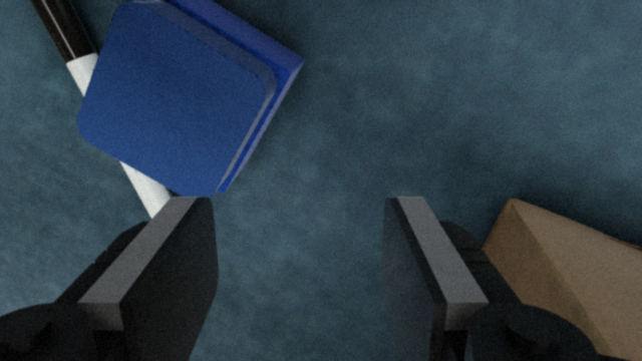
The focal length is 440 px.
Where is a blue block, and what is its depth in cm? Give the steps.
Pixel: (199, 69)
Edges: (102, 44), (261, 135)
Span in the image = √((261 - 102)² + (135 - 44)²) = 183 px
Physical span ≈ 6.8 cm
Depth = focal length · physical span / span in the image = 440 · 6.8 / 183 = 16.3 cm
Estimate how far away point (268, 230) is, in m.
0.254
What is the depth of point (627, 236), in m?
0.231
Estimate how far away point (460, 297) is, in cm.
5.4
